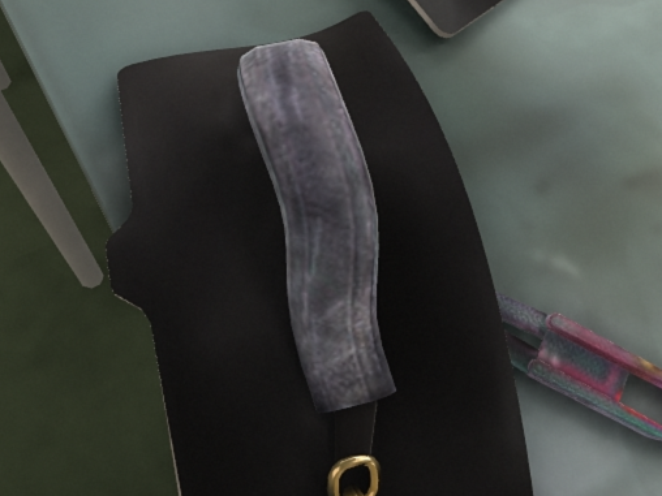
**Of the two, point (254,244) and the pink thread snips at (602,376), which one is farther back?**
The pink thread snips at (602,376).

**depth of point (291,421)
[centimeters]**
Roughly 23.5 cm.

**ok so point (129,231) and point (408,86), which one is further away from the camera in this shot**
Point (408,86).

